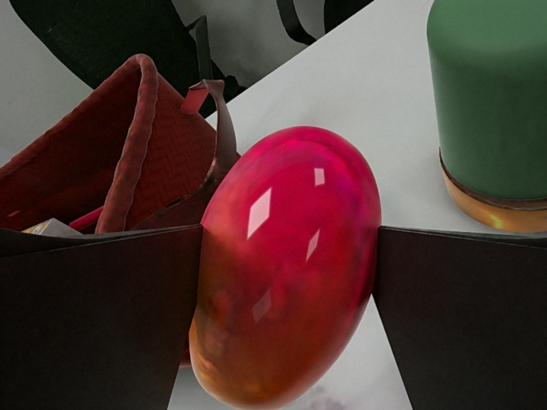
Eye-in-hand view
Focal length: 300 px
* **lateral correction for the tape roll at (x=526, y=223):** right: 6.2 in
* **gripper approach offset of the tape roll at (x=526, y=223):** 2.4 in
